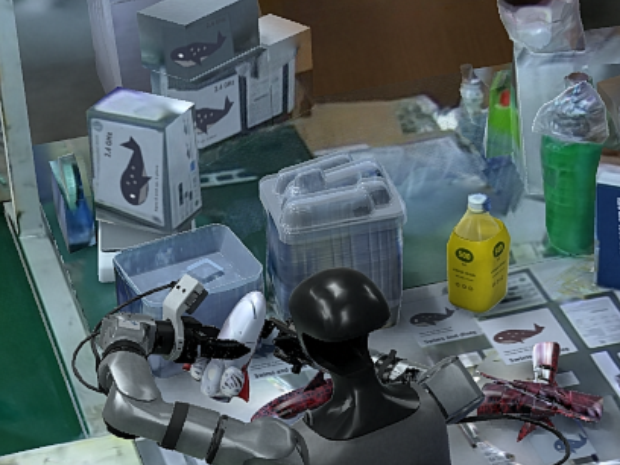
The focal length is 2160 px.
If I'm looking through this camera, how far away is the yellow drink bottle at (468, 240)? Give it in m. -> Somewhere near 3.52 metres.
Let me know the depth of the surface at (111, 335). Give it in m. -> I'd estimate 2.92 metres.
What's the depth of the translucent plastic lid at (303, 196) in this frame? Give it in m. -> Estimated at 3.42 metres.
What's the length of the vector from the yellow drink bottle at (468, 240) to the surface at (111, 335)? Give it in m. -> Around 0.80 metres.
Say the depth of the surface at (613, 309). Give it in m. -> About 3.58 metres.
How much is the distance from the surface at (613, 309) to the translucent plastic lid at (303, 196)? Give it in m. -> The distance is about 0.57 metres.
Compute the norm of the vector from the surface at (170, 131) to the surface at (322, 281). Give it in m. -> ~0.91 metres
